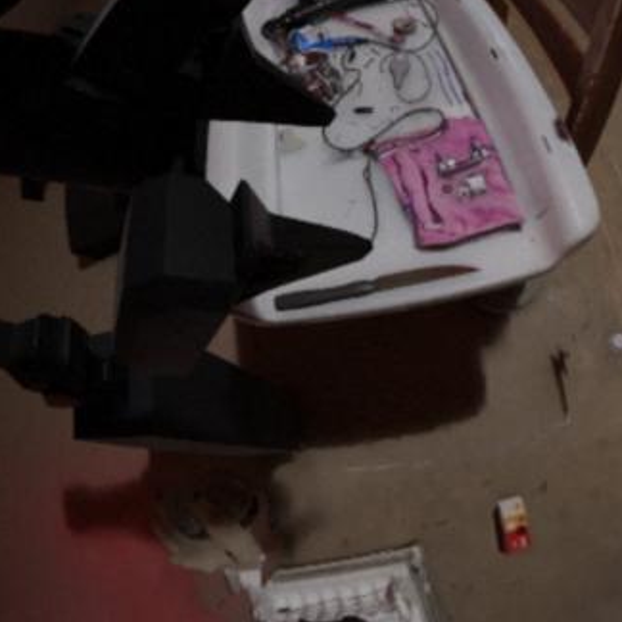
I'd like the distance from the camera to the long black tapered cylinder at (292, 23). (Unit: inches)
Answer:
Approximately 24.0 inches
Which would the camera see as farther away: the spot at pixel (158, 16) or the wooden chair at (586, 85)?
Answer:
The wooden chair at (586, 85)
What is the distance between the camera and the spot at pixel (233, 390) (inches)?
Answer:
Approximately 27.4 inches
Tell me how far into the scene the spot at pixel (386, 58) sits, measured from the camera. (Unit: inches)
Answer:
Approximately 22.0 inches
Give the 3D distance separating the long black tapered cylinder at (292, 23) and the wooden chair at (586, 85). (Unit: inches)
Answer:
Approximately 19.7 inches
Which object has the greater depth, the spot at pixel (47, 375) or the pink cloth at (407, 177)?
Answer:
The pink cloth at (407, 177)
